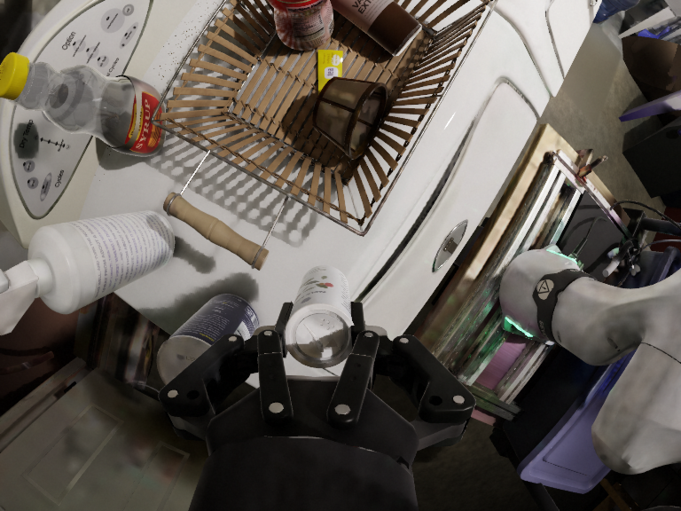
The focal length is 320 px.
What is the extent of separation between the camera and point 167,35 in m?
0.324

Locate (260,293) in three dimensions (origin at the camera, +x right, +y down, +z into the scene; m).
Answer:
(-0.106, 0.050, 0.406)

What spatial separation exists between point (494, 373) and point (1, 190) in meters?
0.951

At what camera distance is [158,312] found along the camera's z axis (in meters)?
0.411

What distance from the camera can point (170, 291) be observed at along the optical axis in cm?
40.3

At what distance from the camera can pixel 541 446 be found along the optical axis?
18.12 inches

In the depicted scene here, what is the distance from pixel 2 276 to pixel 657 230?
101.9 centimetres

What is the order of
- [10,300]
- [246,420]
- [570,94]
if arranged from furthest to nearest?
1. [570,94]
2. [10,300]
3. [246,420]

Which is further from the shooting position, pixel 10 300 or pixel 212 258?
pixel 212 258

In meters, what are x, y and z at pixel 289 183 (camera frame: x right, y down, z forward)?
(-0.049, -0.070, 0.298)

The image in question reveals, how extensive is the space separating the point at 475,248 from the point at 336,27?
1.459ft

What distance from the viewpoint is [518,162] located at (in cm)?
125.9

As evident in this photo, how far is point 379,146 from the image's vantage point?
1.103 ft

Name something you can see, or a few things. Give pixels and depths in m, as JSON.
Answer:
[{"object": "small white shaker", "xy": [315, 338], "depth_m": 0.176}, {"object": "white bottle", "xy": [119, 254], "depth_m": 0.258}, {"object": "clear bottle", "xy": [105, 105], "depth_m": 0.226}, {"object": "red capped spice container", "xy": [309, 21], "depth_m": 0.271}, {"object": "slatted basket", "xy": [207, 228], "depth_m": 0.254}, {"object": "white appliance", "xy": [498, 113], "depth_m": 0.392}]

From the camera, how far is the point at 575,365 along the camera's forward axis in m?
0.520

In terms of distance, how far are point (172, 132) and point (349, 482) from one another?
32.1 centimetres

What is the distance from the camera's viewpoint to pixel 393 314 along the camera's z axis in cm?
46.9

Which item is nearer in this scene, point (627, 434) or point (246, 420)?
point (246, 420)
